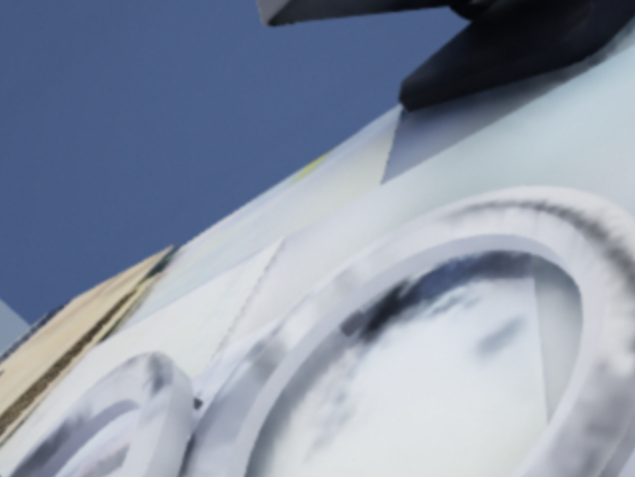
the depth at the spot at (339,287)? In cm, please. Around 11.7 centimetres.
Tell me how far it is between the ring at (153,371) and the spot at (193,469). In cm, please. Around 2.9 centimetres.
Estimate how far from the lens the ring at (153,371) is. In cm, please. Around 11.5 centimetres.
